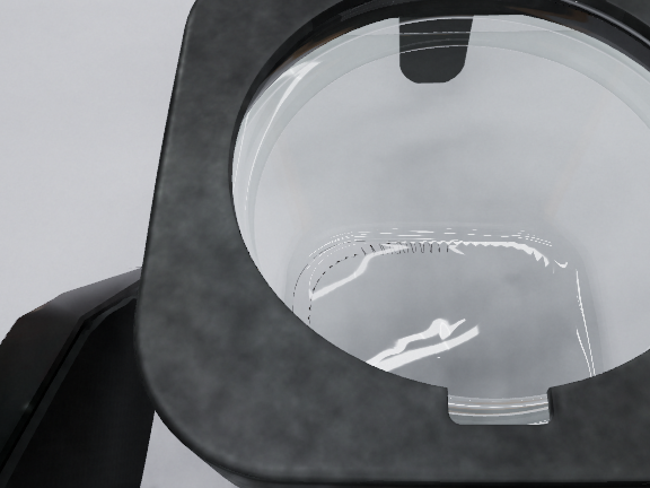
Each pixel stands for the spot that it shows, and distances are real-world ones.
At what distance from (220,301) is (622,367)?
0.04 metres

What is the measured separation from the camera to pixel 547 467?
6.3 cm

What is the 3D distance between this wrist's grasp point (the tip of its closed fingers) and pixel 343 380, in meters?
0.04

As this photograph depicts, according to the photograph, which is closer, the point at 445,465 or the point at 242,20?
the point at 445,465

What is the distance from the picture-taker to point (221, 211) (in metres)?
0.08

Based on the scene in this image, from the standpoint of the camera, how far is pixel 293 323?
7.2 centimetres

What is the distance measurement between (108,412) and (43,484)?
0.052 feet

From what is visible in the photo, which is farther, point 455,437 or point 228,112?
point 228,112

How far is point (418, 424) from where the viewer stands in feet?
0.21

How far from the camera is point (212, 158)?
0.270 feet

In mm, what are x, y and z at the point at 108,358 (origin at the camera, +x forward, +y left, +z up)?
(81, 24, -13)

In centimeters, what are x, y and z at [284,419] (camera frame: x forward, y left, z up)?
(6.7, 0.4, -1.7)

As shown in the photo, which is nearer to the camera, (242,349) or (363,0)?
(242,349)

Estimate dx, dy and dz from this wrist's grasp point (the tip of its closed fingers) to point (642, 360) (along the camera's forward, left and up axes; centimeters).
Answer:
(-3.9, -1.1, -0.7)

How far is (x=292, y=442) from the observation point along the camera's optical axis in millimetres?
66

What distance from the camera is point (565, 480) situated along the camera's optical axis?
0.06 metres

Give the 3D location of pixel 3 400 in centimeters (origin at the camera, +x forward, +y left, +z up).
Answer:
(6.6, 2.9, -1.4)

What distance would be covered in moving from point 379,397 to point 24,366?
0.04 m

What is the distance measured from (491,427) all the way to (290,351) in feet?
0.07

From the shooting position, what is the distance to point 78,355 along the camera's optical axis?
0.238 feet

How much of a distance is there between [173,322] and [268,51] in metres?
0.04

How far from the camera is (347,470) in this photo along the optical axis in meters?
0.06

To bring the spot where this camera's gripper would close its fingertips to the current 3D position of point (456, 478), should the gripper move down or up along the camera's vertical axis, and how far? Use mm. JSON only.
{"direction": "down", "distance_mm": 17}
